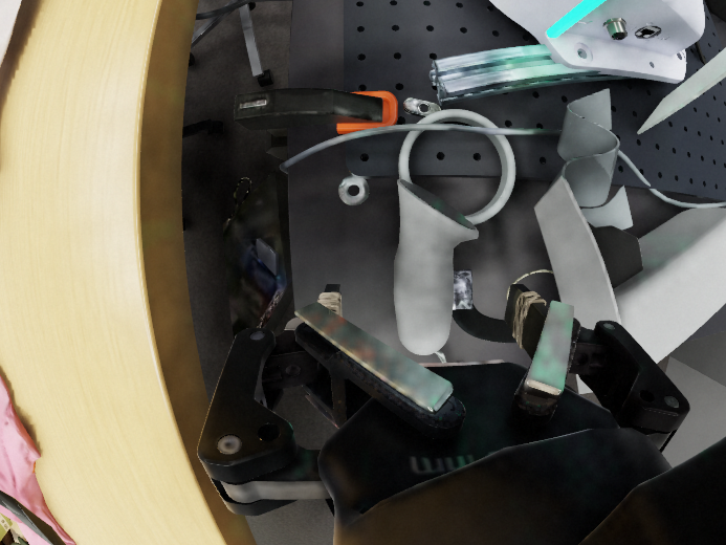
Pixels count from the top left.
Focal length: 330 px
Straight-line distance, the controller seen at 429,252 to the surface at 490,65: 5.3 inches.
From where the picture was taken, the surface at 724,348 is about 21.9 inches away.
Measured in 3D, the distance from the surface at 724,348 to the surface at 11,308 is 54.9 inches.
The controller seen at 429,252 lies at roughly 7.3 inches from the camera.
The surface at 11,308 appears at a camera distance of 4.1 inches.
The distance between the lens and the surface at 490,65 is 7.0 inches.
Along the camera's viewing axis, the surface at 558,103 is 7.6 inches out.
